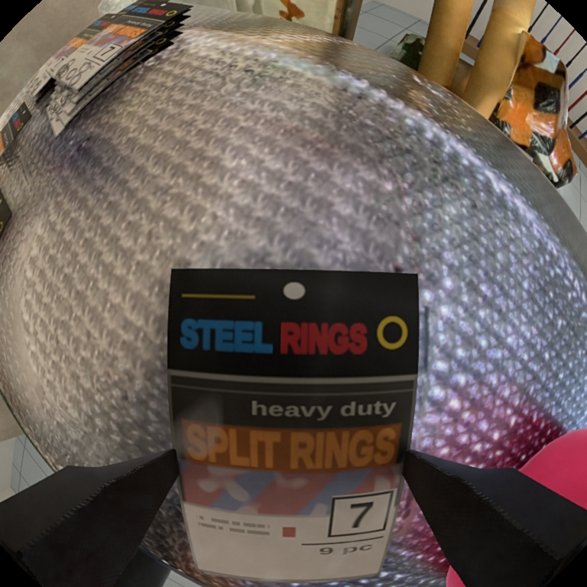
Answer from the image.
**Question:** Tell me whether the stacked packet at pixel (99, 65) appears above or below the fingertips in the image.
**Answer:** above

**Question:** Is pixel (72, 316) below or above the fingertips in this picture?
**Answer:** above

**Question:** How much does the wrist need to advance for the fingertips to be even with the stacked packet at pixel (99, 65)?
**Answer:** 0.7 cm

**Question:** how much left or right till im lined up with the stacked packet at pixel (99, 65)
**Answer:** 13.1 cm to the left

